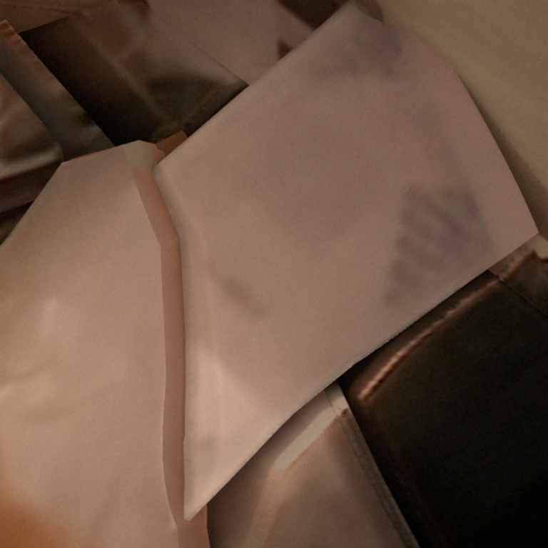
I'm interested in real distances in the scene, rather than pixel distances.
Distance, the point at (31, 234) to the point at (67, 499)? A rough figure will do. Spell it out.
Nine centimetres
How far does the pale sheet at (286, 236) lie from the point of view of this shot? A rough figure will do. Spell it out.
Forty-seven centimetres
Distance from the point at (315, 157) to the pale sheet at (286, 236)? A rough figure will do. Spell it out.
Three centimetres
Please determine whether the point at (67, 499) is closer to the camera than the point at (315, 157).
Yes
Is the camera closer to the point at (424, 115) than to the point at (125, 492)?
No
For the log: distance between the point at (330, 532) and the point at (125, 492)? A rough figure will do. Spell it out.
Six centimetres
